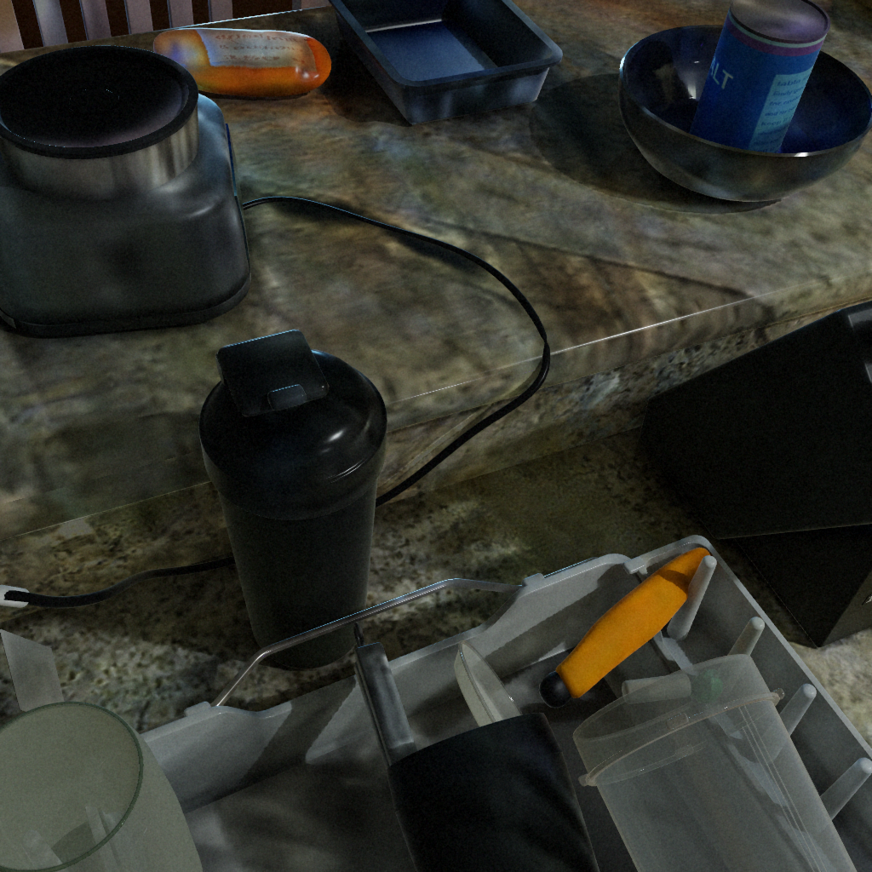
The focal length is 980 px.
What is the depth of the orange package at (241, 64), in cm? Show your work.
True size ≈ 5.3 cm
Opposite edges: (240, 96), (243, 29)
Size in pixels = √((243 − 240)² + (96 − 29)²) = 67 px
Depth = focal length × true size ÷ size in pixels = 980 × 5.3 ÷ 67 = 77.5 cm
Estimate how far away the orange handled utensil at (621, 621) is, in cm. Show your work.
True size ≈ 2.5 cm
Opposite edges: (610, 608), (641, 645)
Size in pixels = √((641 − 610)² + (645 − 608)²) = 48 px
Depth = focal length × true size ÷ size in pixels = 980 × 2.5 ÷ 48 = 51.0 cm
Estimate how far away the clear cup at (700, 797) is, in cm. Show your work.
True size ≈ 8.9 cm
Opposite edges: (618, 831), (800, 757)
Size in pixels = √((800 − 618)² + (831 − 757)²) = 196 px
Depth = focal length × true size ÷ size in pixels = 980 × 8.9 ÷ 196 = 44.5 cm
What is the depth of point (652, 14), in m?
0.945
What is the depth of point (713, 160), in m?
0.683
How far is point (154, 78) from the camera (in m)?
0.599
